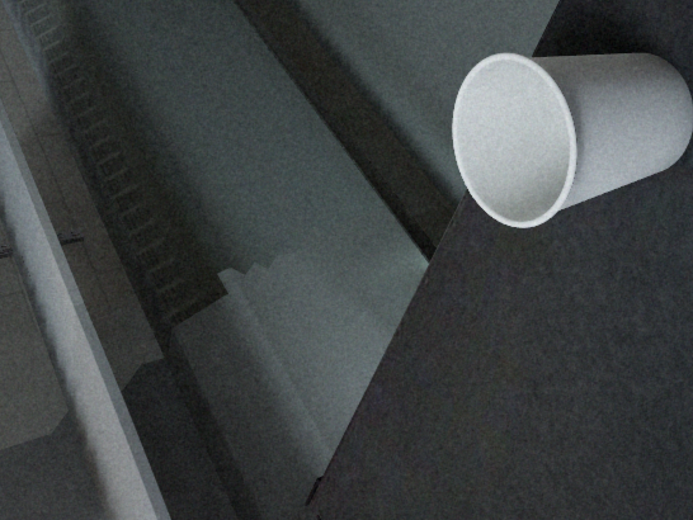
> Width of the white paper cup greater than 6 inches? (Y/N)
N.
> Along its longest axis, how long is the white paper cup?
Around 4 inches.
